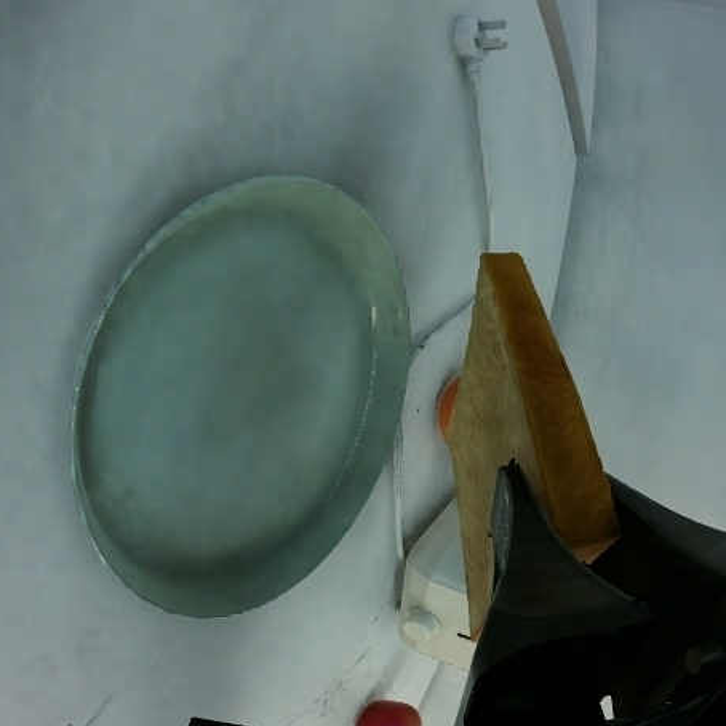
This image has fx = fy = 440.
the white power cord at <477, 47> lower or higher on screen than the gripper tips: Higher
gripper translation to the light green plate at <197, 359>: Left: 11.0cm, up: 2.5cm and forward: 3.9cm
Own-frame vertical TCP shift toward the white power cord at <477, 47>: Up
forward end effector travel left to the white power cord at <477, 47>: 21.3cm
